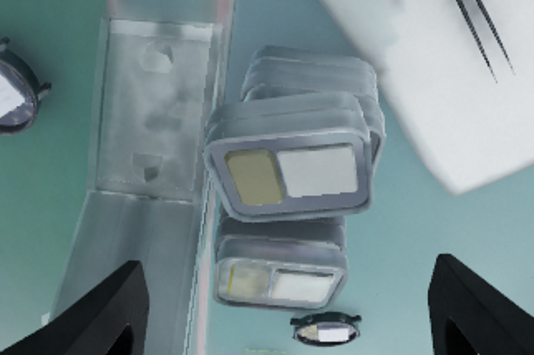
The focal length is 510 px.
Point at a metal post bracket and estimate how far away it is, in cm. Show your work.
Position in the image: (150, 103)
Endpoints: (145, 200), (161, 20)
Size in the image = sqrt((161 - 145)^2 + (200 - 20)^2) = 181 px
Real size ≈ 6.0 cm
Depth = focal length * real size / size in the image = 510 * 6.0 / 181 = 16.9 cm
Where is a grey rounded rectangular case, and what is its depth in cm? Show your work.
Position in the image: (244, 175)
Endpoints: (210, 174), (371, 159)
Size in the image = sqrt((371 - 210)^2 + (174 - 159)^2) = 162 px
Real size ≈ 4.3 cm
Depth = focal length * real size / size in the image = 510 * 4.3 / 162 = 13.5 cm
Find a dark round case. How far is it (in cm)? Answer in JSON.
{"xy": [10, 92], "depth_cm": 17.2}
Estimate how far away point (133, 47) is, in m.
0.16
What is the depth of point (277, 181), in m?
0.14
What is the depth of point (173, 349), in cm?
13.2
